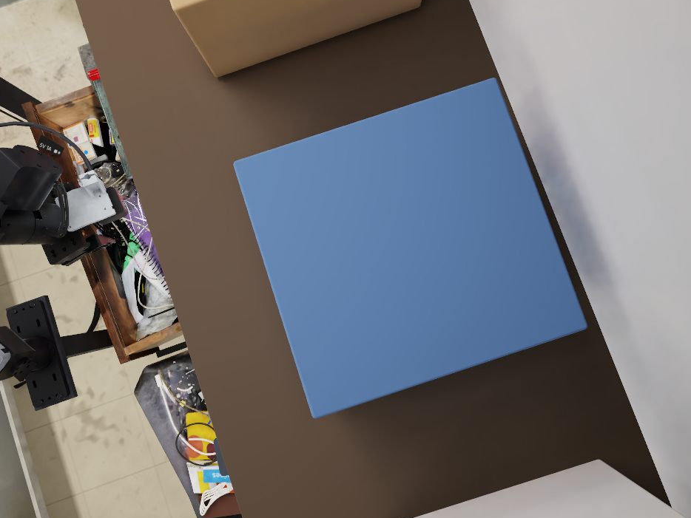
Looking at point (233, 239) and the blue carton at pixel (358, 252), what sits nearer the lens is the blue carton at pixel (358, 252).
Point (215, 491) has a depth from the camera of 1009 millimetres.
Of point (669, 96) and point (75, 107), the one in front from the camera's view is point (669, 96).
As for point (658, 517) and point (498, 482), the farther away is point (498, 482).
The camera depth at point (297, 74) is 393 millimetres.
From the blue carton at pixel (358, 252) to point (75, 107) it is 1047 millimetres.
